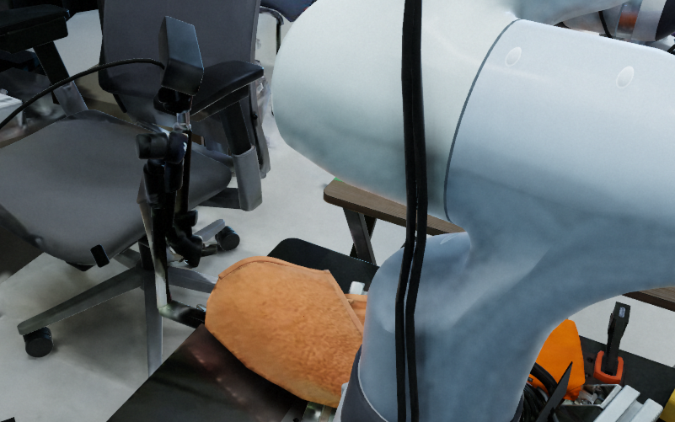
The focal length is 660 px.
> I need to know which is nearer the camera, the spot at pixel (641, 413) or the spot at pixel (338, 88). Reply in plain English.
The spot at pixel (641, 413) and the spot at pixel (338, 88) differ in depth, and the closer of them is the spot at pixel (338, 88).
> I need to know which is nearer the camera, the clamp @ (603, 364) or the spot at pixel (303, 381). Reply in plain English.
The clamp @ (603, 364) and the spot at pixel (303, 381) differ in depth, and the closer of them is the spot at pixel (303, 381).
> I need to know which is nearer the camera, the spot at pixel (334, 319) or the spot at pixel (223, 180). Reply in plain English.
The spot at pixel (334, 319) and the spot at pixel (223, 180) differ in depth, and the closer of them is the spot at pixel (334, 319).
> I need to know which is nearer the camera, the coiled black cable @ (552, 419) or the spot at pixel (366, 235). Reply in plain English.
The coiled black cable @ (552, 419) and the spot at pixel (366, 235) differ in depth, and the closer of them is the coiled black cable @ (552, 419).
